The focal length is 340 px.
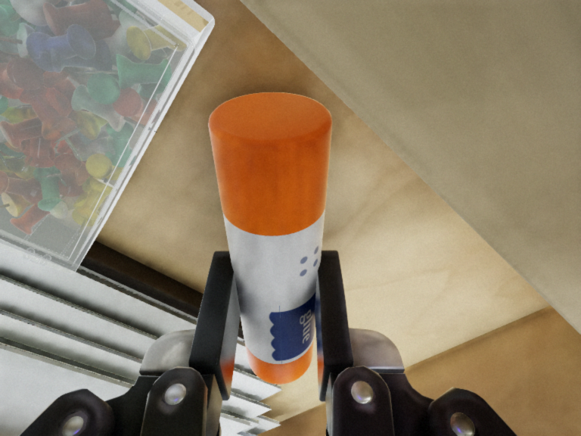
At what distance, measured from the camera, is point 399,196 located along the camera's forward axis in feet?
0.426

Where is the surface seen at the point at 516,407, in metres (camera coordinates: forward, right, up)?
(0.163, 0.108, -0.090)

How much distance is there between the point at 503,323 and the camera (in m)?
0.185

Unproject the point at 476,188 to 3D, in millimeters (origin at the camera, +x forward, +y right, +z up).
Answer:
(26, 14, 2)

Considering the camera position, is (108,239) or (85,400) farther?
(108,239)

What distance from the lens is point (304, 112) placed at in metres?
0.075

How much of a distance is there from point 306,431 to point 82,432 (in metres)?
0.223

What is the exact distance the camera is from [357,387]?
71 millimetres

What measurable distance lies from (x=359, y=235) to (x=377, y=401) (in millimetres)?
80

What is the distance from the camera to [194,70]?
3.94 inches

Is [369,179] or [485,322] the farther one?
[485,322]

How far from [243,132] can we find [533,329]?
0.186m

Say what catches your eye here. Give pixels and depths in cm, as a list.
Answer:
- orange glue stick (287, 266): 8.8 cm

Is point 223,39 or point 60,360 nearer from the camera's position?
point 223,39

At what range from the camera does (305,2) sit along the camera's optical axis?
0.060ft

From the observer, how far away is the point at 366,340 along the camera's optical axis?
0.085 metres

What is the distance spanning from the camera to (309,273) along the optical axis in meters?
0.095
